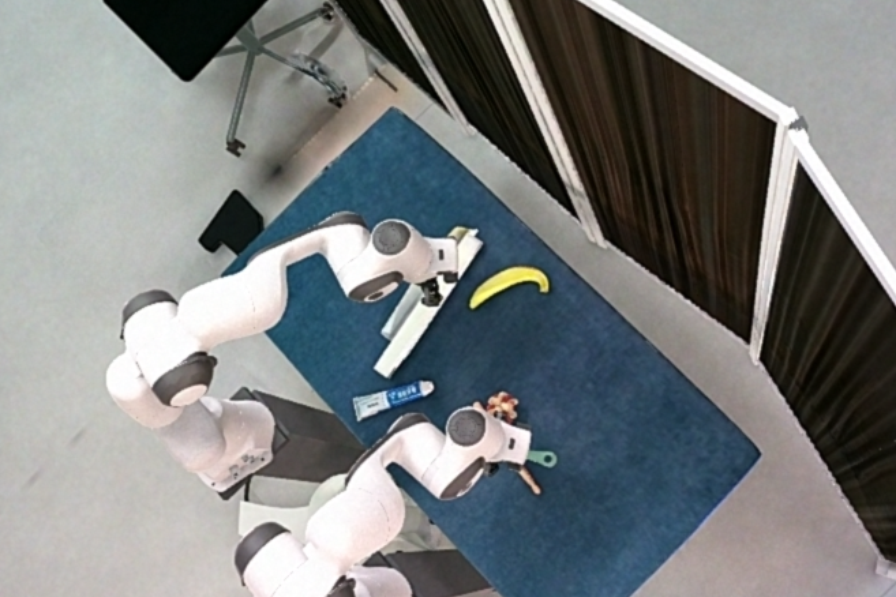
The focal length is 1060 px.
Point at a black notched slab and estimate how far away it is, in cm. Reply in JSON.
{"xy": [233, 229], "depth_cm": 338.4}
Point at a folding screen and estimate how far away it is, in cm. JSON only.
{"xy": [739, 256], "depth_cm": 207.4}
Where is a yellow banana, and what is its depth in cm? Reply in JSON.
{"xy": [533, 274], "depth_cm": 234.4}
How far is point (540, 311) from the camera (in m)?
2.351
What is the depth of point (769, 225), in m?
1.702
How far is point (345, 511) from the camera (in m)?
1.669
